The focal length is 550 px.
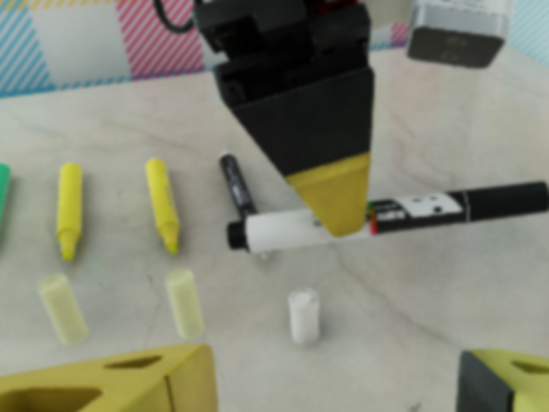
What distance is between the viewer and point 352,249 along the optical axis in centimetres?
37.9

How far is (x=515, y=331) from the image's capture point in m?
0.307

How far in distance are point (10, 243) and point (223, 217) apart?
5.77 inches

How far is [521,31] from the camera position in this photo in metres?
0.668

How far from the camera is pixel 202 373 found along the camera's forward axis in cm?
7.5

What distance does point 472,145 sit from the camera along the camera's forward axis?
48.3cm

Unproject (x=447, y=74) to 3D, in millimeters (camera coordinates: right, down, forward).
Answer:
(203, -153, 616)

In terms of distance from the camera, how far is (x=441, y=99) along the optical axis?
1.850ft

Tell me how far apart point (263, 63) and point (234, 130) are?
0.309 m

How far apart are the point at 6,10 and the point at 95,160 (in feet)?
0.821

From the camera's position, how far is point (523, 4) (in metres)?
0.655

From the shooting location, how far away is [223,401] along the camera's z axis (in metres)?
0.292

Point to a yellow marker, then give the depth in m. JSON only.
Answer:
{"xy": [160, 192], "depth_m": 0.430}

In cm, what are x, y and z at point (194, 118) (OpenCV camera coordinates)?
(-7.4, -8.7, 56.3)

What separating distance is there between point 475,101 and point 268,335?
36.5cm
